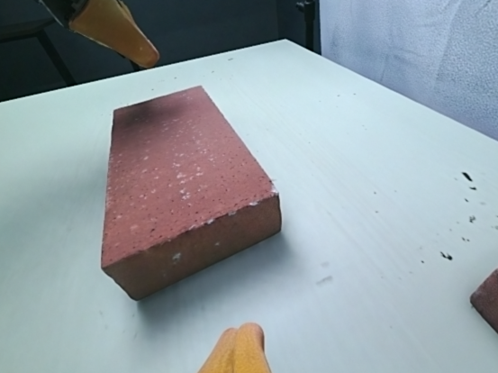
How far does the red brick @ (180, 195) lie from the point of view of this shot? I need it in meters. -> 0.181
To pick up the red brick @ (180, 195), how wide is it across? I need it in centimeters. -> 11.9
